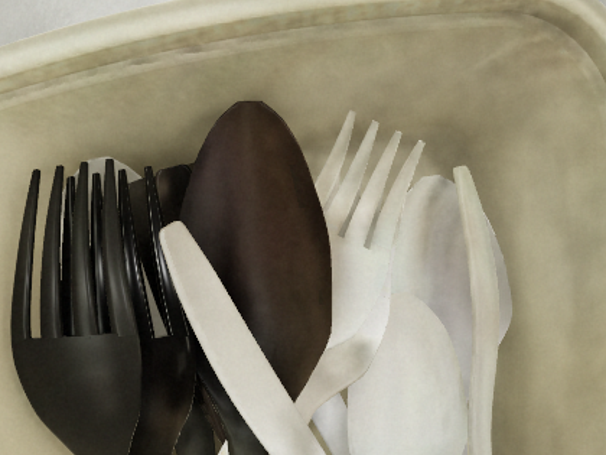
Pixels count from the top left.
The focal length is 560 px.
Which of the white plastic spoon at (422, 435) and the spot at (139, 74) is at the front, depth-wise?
The spot at (139, 74)
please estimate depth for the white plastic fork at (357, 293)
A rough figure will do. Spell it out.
Twelve centimetres
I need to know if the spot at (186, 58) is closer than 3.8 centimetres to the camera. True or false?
False
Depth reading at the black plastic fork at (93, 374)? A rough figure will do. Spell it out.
Ten centimetres
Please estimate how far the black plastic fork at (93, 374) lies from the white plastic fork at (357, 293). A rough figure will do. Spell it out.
Six centimetres
